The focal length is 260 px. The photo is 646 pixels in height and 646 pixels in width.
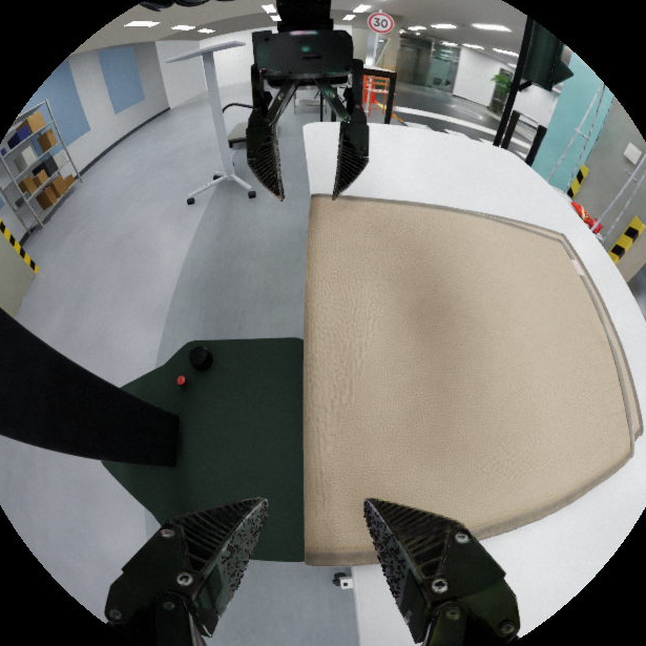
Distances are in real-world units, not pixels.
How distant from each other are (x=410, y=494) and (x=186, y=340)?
1.15 m

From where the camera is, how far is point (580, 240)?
0.28 meters

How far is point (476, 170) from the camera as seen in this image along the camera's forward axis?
0.35 meters

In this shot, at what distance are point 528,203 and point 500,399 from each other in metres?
0.39

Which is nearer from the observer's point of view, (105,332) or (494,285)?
(494,285)

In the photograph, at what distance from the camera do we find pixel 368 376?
0.536ft

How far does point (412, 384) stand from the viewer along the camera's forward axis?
16.0 centimetres

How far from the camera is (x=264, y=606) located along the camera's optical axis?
49.3 cm

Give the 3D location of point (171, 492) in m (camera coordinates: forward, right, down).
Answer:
(0.478, -0.393, 0.438)

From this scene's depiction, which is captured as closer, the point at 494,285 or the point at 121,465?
the point at 494,285

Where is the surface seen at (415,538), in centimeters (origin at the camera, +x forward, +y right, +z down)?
(6.3, 3.3, 7.6)

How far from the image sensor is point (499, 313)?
189 millimetres

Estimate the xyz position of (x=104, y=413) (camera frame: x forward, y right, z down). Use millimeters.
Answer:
(314, -387, 159)

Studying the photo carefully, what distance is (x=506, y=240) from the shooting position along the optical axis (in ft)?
0.80

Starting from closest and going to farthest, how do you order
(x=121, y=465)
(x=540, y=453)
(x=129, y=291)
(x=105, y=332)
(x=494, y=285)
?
(x=540, y=453), (x=494, y=285), (x=121, y=465), (x=105, y=332), (x=129, y=291)

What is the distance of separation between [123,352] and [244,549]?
1.35m

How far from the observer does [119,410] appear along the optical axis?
35.7 centimetres

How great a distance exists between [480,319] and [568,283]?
187 millimetres

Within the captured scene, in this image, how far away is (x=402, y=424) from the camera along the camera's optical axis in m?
0.15

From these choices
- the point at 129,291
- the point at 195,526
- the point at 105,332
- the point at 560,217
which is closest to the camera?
the point at 195,526

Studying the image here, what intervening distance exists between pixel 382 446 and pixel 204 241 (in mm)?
1579

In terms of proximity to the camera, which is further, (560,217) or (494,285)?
(560,217)

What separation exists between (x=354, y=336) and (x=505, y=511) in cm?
17.3
